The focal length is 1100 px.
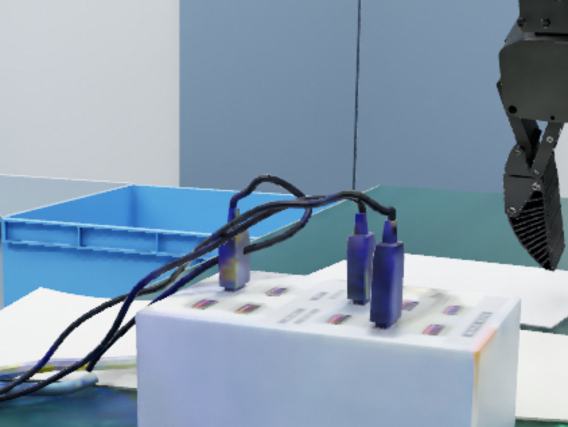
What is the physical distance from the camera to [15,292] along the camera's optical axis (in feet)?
5.144

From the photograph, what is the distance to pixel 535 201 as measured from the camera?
0.655 meters

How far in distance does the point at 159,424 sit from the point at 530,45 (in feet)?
0.967

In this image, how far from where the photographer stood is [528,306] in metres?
0.640

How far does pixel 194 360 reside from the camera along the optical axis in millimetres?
385

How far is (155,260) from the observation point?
4.891 ft

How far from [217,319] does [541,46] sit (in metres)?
0.272

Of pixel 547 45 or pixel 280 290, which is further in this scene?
pixel 547 45

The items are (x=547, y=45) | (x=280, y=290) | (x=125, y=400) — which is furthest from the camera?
(x=547, y=45)

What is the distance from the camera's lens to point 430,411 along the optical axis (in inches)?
13.97

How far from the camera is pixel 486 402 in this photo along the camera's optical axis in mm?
364

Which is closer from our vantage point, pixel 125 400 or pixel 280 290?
pixel 280 290

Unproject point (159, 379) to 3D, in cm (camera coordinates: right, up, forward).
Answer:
(-4.4, -5.9, 39.2)

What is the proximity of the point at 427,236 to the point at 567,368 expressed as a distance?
1.242 ft

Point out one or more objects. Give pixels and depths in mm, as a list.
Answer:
- white charger (427,383): 354 mm

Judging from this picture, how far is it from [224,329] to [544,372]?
195mm

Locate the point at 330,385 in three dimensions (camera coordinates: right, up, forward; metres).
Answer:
(0.016, -0.058, 0.367)

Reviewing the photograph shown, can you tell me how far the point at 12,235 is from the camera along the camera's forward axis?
155.6cm
